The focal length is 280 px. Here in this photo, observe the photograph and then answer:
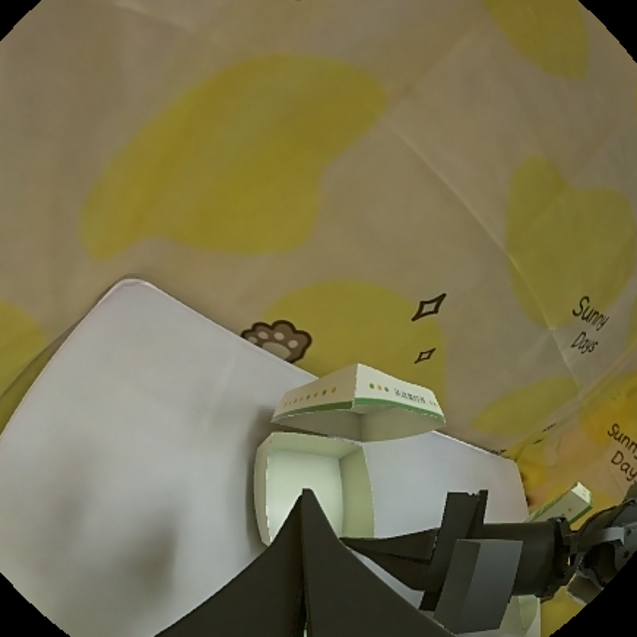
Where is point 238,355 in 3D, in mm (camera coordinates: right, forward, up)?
(-93, 317, -44)

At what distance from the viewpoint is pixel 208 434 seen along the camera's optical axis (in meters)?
0.23

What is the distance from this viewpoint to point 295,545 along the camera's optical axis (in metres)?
0.05

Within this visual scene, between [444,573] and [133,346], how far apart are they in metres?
0.32

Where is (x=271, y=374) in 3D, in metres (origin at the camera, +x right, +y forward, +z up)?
(-0.057, 0.329, -0.068)

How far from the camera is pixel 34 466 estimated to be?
0.11 metres

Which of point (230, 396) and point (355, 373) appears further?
point (230, 396)

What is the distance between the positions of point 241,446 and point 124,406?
0.12m

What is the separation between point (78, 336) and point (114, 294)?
0.07 metres

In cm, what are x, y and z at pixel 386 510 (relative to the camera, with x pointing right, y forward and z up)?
(8.7, 29.1, -24.3)

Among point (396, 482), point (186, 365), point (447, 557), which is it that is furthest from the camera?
point (396, 482)

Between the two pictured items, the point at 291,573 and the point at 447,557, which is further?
the point at 447,557

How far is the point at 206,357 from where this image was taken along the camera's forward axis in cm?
28.8

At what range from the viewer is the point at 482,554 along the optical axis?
0.225 feet

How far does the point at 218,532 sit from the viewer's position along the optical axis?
0.587ft

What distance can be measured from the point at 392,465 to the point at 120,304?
1.307 feet

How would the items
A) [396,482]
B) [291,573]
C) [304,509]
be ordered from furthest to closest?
[396,482] → [304,509] → [291,573]

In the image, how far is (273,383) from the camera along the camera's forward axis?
0.32 m

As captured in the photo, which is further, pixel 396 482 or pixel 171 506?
pixel 396 482

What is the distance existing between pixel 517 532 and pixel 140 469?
28.1cm

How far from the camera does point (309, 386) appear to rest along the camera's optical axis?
22.3cm

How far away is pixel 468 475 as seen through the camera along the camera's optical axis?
43.7cm

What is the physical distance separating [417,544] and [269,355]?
268 mm
